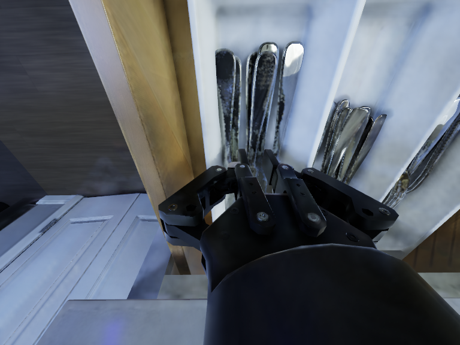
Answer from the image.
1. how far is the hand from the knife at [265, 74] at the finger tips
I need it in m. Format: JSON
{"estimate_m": 0.077}
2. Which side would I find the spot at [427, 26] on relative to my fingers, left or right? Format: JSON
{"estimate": "right"}
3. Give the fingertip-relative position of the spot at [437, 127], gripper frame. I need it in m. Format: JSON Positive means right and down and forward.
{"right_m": 0.194, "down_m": -0.029, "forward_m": 0.010}
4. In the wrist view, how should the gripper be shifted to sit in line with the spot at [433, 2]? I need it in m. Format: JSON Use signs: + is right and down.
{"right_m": 0.127, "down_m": -0.122}
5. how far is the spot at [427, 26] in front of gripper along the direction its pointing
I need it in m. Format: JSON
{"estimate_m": 0.012}
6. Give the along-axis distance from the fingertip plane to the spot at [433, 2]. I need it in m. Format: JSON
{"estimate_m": 0.012}
